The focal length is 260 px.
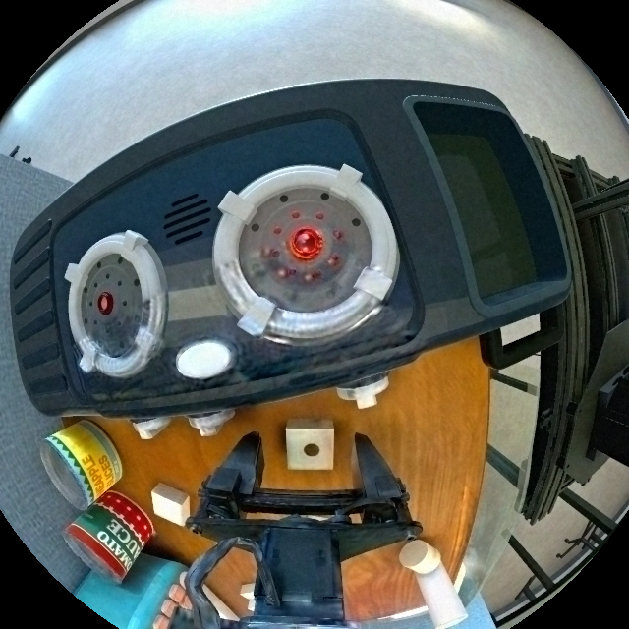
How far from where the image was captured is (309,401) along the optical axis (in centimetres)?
15.6

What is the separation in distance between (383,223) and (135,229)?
132mm

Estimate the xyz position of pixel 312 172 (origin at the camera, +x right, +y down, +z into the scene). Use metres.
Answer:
(-0.001, -0.065, 0.105)

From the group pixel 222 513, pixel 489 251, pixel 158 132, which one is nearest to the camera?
pixel 222 513

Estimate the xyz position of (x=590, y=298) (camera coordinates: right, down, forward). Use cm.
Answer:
(35.8, -2.1, 19.0)

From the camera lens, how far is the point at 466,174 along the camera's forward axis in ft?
0.470

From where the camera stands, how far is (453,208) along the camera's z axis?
11.0 cm

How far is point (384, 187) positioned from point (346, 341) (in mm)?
77

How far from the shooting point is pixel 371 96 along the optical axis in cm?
11.0

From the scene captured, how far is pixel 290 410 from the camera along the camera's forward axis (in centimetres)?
15.6

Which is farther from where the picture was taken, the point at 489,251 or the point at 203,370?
the point at 489,251

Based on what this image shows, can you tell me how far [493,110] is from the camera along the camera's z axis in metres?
0.108

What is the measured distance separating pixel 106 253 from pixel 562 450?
44.0 centimetres

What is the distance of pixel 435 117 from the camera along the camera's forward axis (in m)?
0.124

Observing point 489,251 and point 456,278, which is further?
point 489,251

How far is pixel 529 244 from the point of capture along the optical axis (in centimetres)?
14.2

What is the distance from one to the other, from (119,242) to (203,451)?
15.1 cm
